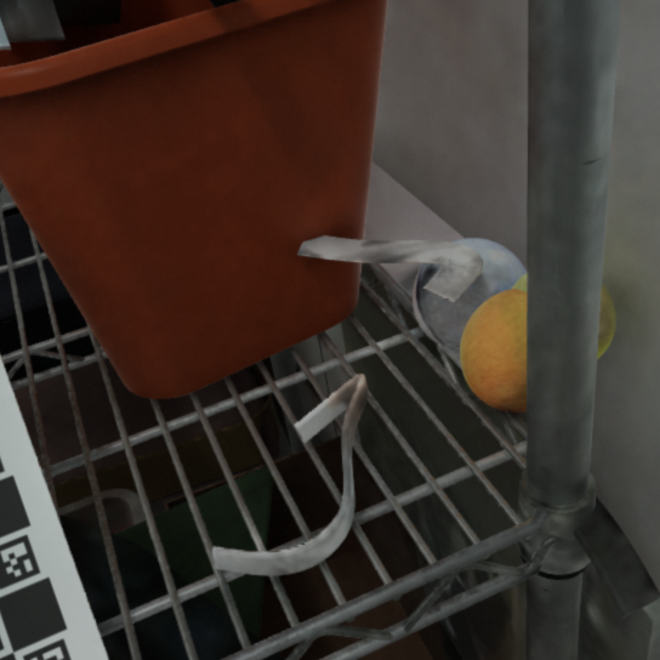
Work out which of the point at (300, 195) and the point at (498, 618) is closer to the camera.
The point at (300, 195), it seems.
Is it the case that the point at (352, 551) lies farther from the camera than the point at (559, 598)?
Yes.
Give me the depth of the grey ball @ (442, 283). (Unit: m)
It's roughly 0.392 metres from the lens.
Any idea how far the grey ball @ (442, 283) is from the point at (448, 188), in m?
Straight line: 0.178 metres.
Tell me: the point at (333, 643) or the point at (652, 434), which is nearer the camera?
The point at (652, 434), by the look of it.
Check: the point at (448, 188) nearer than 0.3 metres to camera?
No.
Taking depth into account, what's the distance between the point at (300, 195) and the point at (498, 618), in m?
About 0.405 metres apart.
